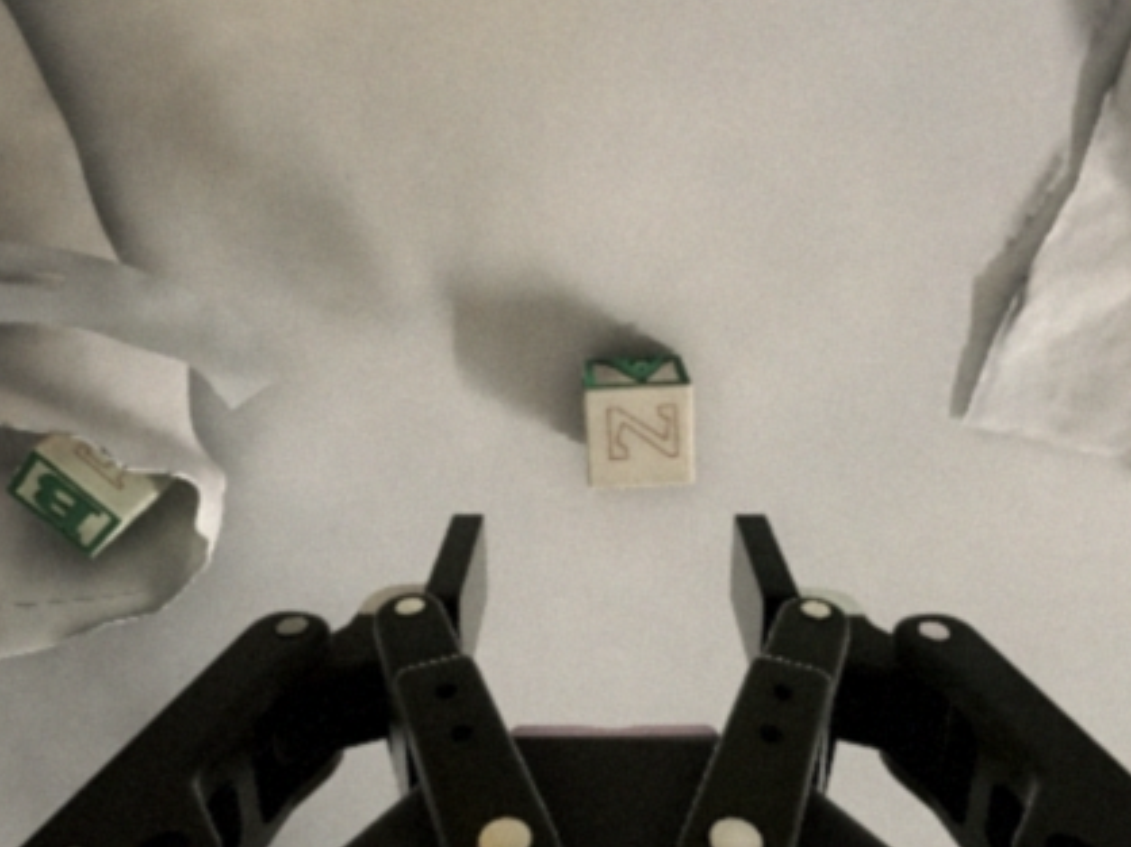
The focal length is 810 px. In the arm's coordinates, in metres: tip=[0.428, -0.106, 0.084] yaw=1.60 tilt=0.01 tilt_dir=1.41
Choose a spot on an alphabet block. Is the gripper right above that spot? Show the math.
Alphabet block: at (653, 399)
Where the gripper would land: (606, 476)
Error right in the picture ≈ 0.013 m
Error up in the picture ≈ 0.023 m
Picture right, in the arm's axes = (cos(yaw), sin(yaw)) = (cos(1.60), sin(1.60)) = (-0.029, 1.000)
Picture up, in the arm's axes = (-sin(yaw), cos(yaw)) = (-1.000, -0.029)
Move = error right × picture right + error up × picture up = 0.013 × (-0.029, 1.000) + 0.023 × (-1.000, -0.029) = (-0.023, 0.012) m
Goal = tip + move = (0.428, -0.106) + (-0.023, 0.012) = (0.405, -0.094) m
Length of the move = √((-0.023)² + 0.012²) = 0.026 m
Lined up (within 0.02 m)? 0.026 ≥ 0.02, so no
